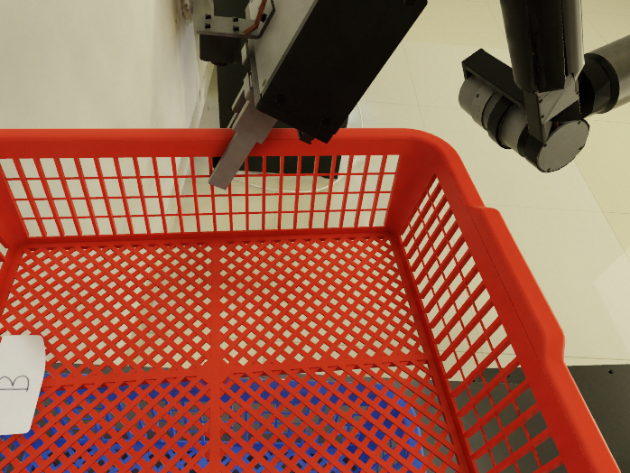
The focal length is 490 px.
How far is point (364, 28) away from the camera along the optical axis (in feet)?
0.730

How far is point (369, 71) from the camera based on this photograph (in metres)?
0.237

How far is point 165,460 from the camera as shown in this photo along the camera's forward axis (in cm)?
27.2

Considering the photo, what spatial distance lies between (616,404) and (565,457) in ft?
2.742

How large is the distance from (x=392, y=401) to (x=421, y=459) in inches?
1.45

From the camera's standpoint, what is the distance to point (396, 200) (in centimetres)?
38.3

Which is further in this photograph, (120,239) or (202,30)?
(120,239)

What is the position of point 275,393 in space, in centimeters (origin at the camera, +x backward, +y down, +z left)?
(-30.3, 9.7, 2.4)

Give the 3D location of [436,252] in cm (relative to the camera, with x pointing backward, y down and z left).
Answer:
(-33.6, 1.1, -8.3)

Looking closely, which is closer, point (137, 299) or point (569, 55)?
point (137, 299)

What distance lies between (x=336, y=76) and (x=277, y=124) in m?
1.413

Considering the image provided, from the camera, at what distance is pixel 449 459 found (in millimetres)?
287

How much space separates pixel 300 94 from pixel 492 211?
0.442 ft

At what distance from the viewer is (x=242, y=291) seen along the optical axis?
1.155 feet

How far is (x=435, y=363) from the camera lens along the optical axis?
328 millimetres

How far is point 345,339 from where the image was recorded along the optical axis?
334 mm

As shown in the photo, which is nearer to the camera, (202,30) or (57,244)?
(202,30)
